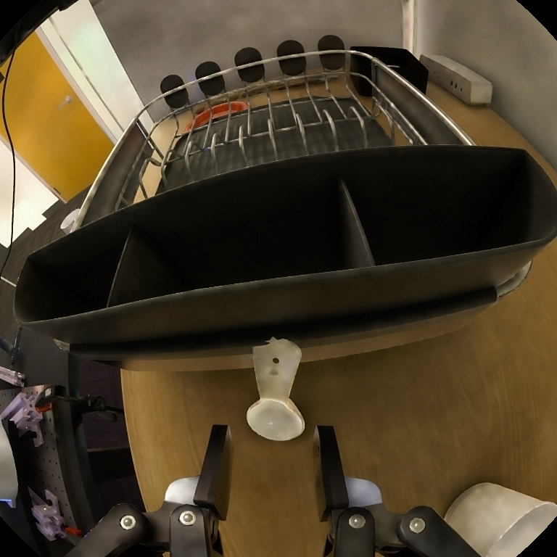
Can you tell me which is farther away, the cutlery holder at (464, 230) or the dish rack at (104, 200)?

dish rack

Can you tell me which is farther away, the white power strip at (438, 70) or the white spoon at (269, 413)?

white power strip

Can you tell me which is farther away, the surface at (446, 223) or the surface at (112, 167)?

surface at (112, 167)

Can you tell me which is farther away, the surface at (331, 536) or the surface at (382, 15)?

surface at (382, 15)

